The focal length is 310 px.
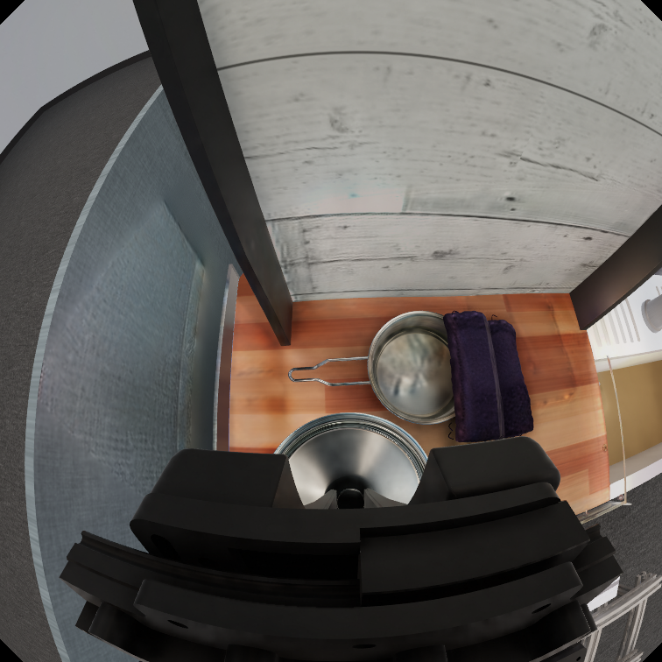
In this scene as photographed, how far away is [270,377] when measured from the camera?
0.903 feet

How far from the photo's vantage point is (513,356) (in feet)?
0.85

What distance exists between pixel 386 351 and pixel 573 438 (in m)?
0.22

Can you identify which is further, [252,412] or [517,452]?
[252,412]

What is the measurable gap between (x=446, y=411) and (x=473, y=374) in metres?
0.04

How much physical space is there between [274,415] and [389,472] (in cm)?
13.7

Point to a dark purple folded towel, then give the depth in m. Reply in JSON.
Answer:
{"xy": [491, 406], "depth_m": 0.217}

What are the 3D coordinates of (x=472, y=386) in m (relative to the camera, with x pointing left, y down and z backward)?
(-0.111, 0.043, -0.224)

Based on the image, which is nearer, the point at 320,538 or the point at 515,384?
the point at 320,538

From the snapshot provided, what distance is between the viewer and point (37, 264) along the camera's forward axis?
1057 mm

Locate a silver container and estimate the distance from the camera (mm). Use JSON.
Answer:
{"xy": [396, 369], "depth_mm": 272}

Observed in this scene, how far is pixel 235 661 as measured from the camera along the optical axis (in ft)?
0.06

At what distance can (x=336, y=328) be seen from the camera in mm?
289

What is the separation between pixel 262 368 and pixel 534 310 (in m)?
0.29

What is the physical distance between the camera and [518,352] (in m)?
0.27

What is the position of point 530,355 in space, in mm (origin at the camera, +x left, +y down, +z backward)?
(-200, 25, -269)

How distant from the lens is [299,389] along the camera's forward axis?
270 mm

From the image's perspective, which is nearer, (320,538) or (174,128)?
(320,538)

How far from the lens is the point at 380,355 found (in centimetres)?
27.7
